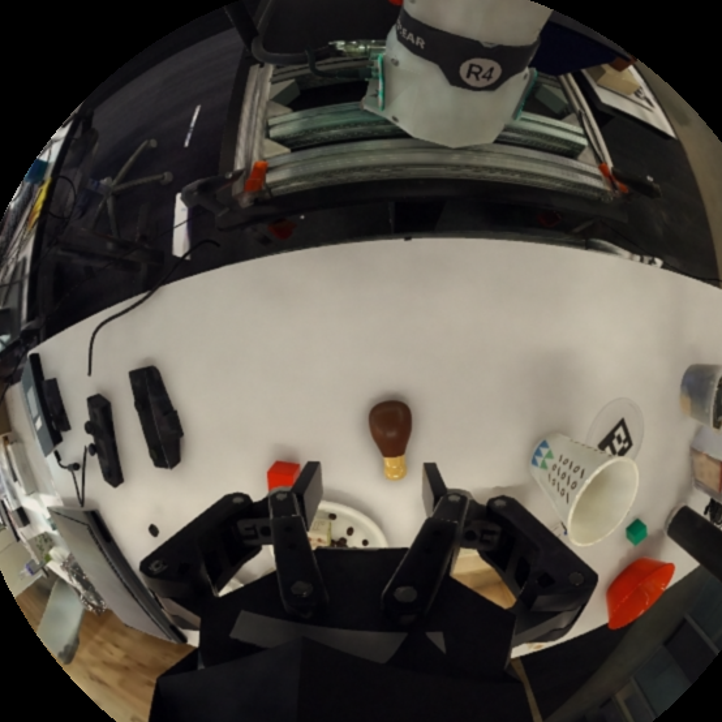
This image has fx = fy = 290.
Estimate the vertical offset, in the end effector's frame, from the end-effector axis to the patterned paper cup seen at [585, 506]. Give it in cm.
Answer:
9 centimetres down
Estimate the vertical offset, in the end effector's frame, from the end-effector axis to the surface at [606, 512]. Give it in cm.
Answer:
8 centimetres down
Estimate the vertical offset, in the end effector's frame, from the end-effector axis to the surface at [383, 395]. Give it in cm.
Answer:
2 centimetres up
Estimate the vertical offset, in the end effector's frame, from the end-effector axis to the surface at [593, 532]. Give it in cm.
Answer:
10 centimetres down
alignment move for the black rectangular block seen at [97, 411], in cm?
Answer:
40 centimetres to the left, 0 centimetres up
